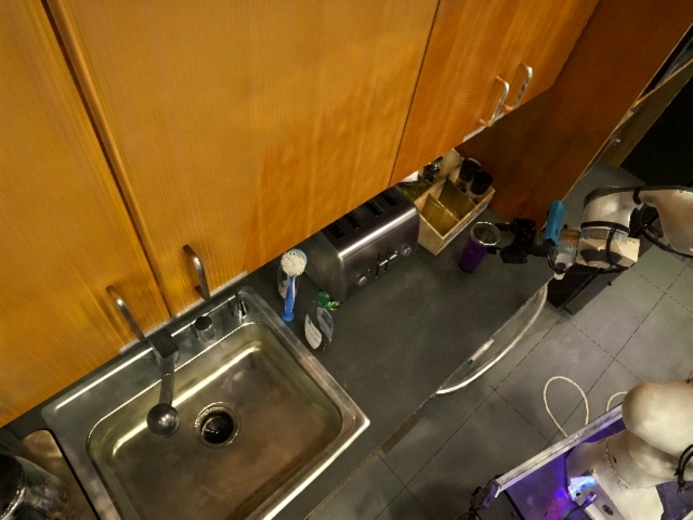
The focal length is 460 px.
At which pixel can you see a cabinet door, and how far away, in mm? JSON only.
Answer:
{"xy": [442, 118], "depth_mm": 842}

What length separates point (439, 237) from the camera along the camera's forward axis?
1.337m

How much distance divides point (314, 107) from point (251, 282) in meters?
0.775

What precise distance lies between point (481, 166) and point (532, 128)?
0.744 feet

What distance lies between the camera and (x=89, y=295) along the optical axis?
52.1cm

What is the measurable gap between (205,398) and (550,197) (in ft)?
3.660

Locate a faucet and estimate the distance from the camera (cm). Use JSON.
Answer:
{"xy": [167, 425], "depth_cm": 84.8}

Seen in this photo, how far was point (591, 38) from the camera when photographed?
3.433ft

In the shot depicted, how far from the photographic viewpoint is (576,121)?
1.170 m

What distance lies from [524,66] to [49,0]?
855 mm

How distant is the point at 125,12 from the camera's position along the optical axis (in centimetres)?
34.6

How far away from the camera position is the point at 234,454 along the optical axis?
1.135 meters

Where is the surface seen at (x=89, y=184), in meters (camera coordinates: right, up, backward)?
(-0.237, 0.069, -0.425)

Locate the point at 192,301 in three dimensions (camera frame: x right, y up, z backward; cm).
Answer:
(-22.7, -6.1, -67.8)

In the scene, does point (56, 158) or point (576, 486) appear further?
point (576, 486)

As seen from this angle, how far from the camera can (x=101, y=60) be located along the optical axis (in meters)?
0.357

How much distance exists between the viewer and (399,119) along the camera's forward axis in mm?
740

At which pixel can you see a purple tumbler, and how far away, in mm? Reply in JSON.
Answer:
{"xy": [489, 235], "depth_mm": 1312}

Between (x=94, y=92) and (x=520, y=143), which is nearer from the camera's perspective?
(x=94, y=92)

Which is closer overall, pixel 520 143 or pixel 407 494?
pixel 520 143
